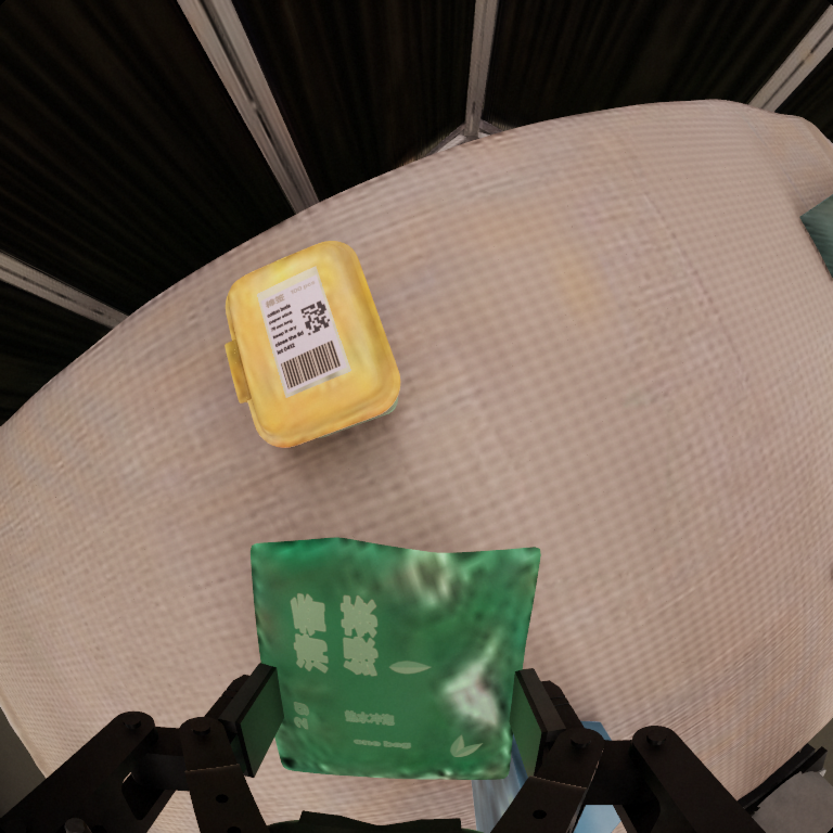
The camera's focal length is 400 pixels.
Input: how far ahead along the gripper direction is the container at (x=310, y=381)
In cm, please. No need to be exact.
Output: 4 centimetres
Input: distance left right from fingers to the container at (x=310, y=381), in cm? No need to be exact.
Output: left 4 centimetres
